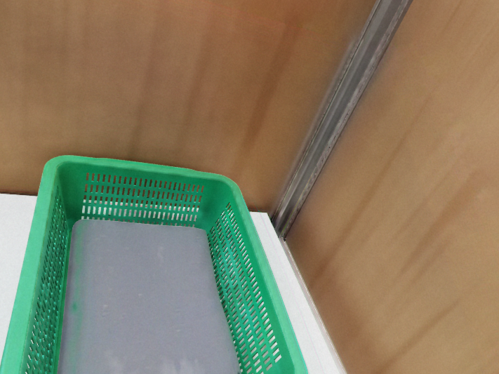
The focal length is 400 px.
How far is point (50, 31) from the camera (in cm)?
46.4
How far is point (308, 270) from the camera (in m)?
0.70
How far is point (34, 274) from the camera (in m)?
0.38
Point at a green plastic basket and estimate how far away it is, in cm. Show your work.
Pixel: (44, 274)
Edges: (15, 297), (277, 287)
Span in the image = √((277 − 15)² + (297 − 287)²) = 262 px
Actual span ≈ 26.5 cm
Depth = focal length × actual span ÷ span in the image = 400 × 26.5 ÷ 262 = 40.5 cm
